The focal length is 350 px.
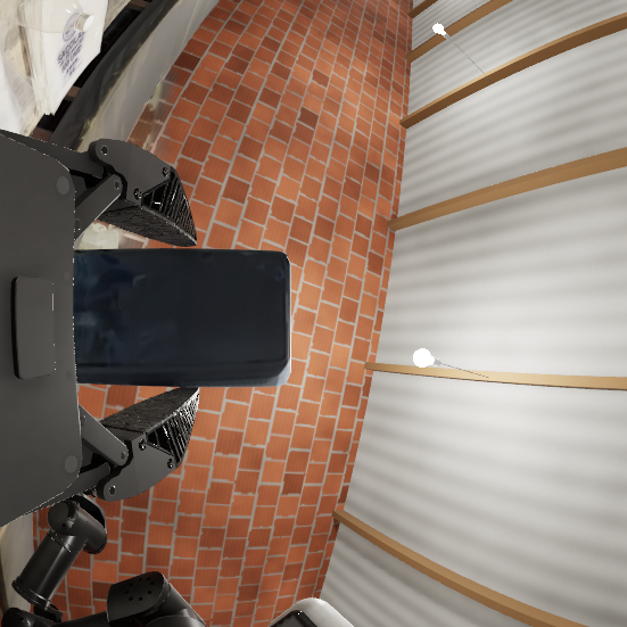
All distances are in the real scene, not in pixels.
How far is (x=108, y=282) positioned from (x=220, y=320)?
0.07 metres

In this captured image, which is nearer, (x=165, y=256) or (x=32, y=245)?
(x=32, y=245)

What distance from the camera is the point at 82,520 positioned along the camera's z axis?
0.47 metres

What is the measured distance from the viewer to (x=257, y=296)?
19.8 cm

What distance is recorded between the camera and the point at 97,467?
9.4 centimetres

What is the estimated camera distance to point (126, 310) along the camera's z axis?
171 millimetres

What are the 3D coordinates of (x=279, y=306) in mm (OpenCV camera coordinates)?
(-20, -4, 202)

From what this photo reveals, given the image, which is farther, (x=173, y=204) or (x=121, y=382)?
(x=121, y=382)

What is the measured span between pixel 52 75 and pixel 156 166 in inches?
30.97

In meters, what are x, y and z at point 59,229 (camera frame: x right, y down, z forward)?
(-0.059, -0.020, 0.064)

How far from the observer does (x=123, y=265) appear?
172 millimetres

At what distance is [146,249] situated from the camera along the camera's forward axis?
0.582 feet

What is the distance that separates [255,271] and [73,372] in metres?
0.14

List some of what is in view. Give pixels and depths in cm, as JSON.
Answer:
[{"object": "clear empty bottle", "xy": [65, 11], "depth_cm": 23.6}, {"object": "phone", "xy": [203, 316], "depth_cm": 18.6}]

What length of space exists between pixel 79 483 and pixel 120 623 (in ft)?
1.54

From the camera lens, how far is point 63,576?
0.39 metres

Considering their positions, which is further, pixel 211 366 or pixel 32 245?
pixel 211 366

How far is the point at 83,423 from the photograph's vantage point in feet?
0.28
